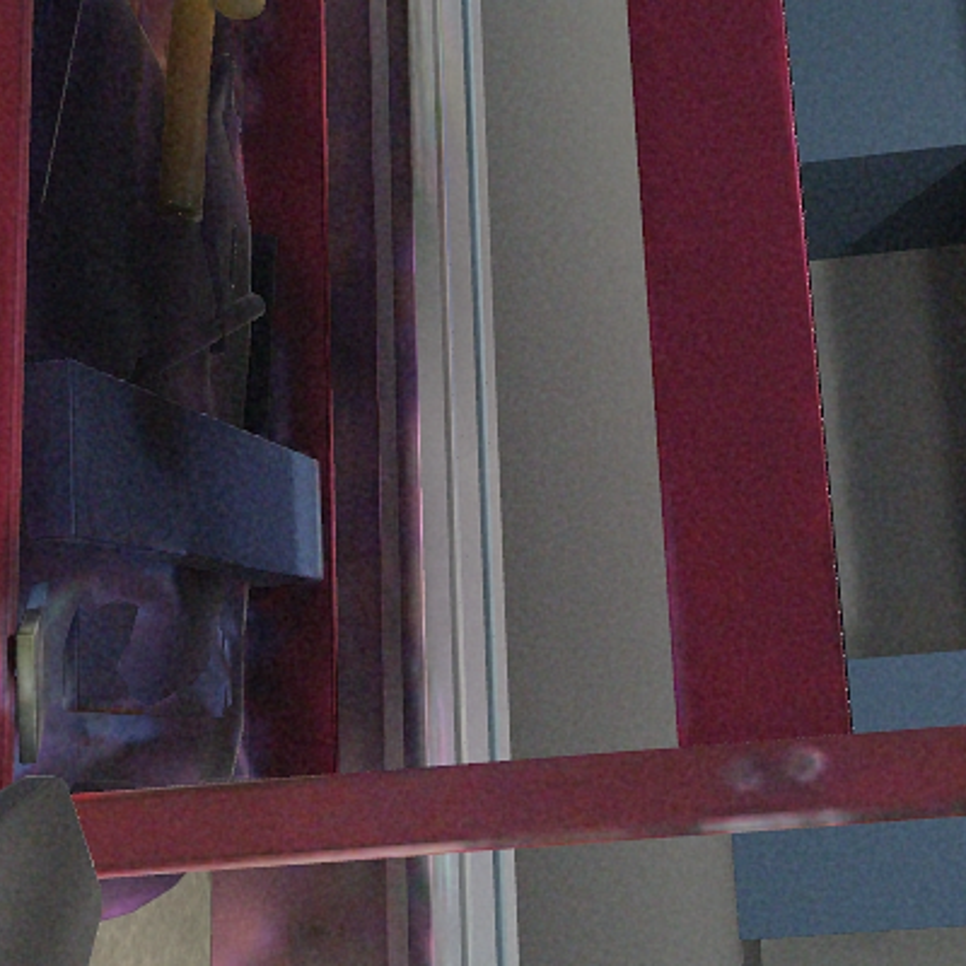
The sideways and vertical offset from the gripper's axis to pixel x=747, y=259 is 0.015 metres to the right and 0.119 metres down.
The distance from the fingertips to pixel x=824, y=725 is 0.377 metres.
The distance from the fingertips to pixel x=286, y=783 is 0.418 metres.
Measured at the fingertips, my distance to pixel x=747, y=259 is 0.421 metres.
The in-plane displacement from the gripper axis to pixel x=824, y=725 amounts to 0.039 metres to the right and 0.239 metres down.
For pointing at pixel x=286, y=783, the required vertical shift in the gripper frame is down.
